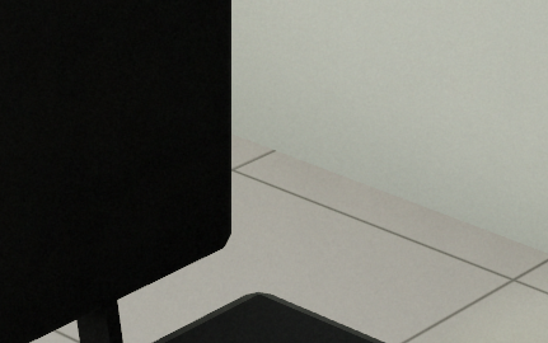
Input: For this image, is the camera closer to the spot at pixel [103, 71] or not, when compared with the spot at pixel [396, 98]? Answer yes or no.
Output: Yes
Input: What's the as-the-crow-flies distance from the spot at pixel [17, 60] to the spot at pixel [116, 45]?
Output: 14 centimetres
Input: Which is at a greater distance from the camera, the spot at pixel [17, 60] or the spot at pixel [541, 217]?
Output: The spot at pixel [541, 217]
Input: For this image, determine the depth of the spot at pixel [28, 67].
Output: 225 centimetres
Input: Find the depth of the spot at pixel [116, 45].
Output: 234 centimetres
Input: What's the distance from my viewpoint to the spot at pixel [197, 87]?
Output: 246 centimetres
